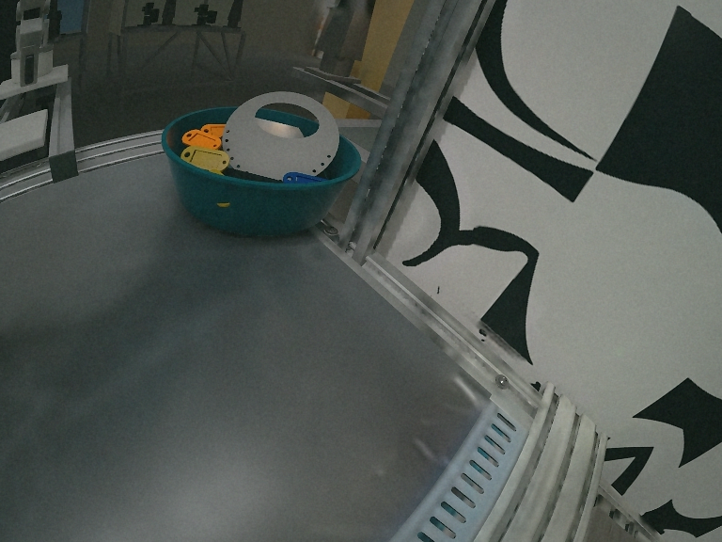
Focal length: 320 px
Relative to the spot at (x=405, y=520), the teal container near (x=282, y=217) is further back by 10 centimetres.
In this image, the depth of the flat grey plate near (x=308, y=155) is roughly 26 centimetres.
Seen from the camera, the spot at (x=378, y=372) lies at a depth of 18 centimetres.
